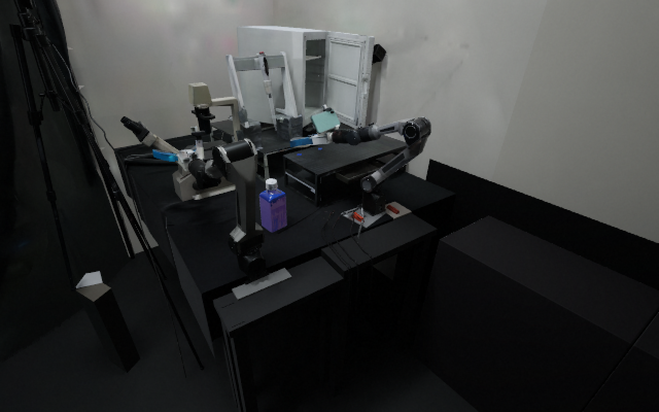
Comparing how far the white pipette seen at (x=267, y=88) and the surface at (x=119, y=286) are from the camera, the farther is the surface at (x=119, y=286).
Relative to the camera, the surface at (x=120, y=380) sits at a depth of 147 centimetres.
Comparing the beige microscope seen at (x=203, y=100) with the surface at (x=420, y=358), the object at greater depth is the surface at (x=420, y=358).
